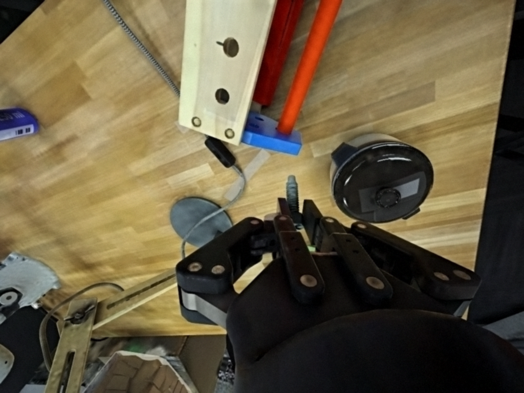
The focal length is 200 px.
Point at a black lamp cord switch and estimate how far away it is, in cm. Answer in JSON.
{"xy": [215, 142], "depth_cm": 33.4}
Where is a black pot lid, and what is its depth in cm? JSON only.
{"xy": [369, 198], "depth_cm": 27.4}
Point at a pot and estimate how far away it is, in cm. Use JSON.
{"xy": [350, 149], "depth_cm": 26.7}
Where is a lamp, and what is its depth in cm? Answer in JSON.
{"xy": [81, 311], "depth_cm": 24.8}
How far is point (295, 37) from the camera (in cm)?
25.9
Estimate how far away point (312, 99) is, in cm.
29.3
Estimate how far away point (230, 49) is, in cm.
26.8
